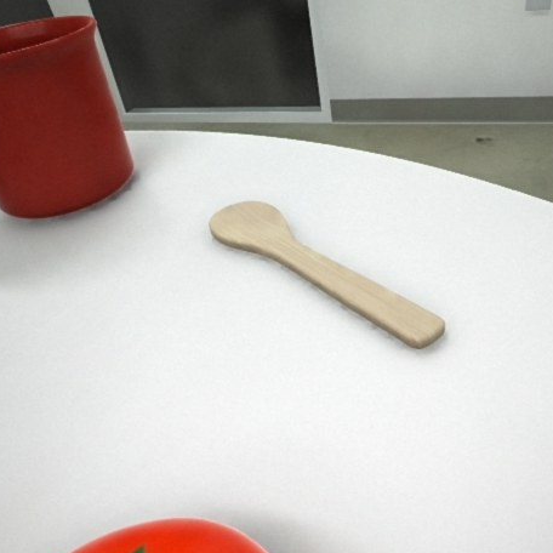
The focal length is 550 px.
Q: I wonder if pixel <519, 355> is further away from the camera than the wooden spoon at pixel <268, 231>.
1: No
2: Yes
A: 1
Q: whats closer to the camera the red mug at pixel <35, 154> or pixel <278, 440>
1: pixel <278, 440>
2: the red mug at pixel <35, 154>
A: 1
Q: From where this photo was taken, how far away is pixel <160, 275>?
1: 23 cm
2: 39 cm
3: 14 cm
4: 66 cm
A: 1
Q: How much is the distance from the red mug at pixel <35, 154> to pixel <104, 149>?
1: 7 cm
2: 5 cm
3: 3 cm
4: 2 cm
A: 3
Q: In this picture, how far from the camera is pixel <324, 439>?
1: 8 cm
2: 15 cm
A: 2
Q: Determine whether pixel <60, 297> is positioned at a distance of less than 16 cm from the camera.
1: No
2: Yes
A: 1
Q: If I'm looking through this camera, how far away is pixel <91, 421>?
1: 17 cm
2: 11 cm
3: 7 cm
4: 4 cm
A: 1
